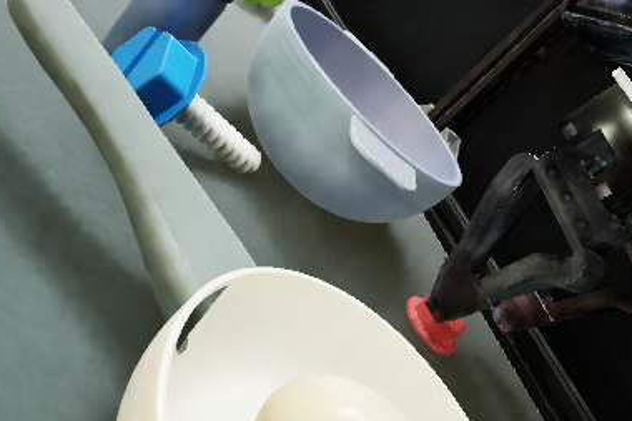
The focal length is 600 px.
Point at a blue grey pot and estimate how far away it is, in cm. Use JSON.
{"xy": [376, 155], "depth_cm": 23.1}
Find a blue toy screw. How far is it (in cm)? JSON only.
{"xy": [178, 77], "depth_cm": 19.9}
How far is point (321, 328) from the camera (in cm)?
19.2
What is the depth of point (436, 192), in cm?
27.5
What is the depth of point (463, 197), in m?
0.432
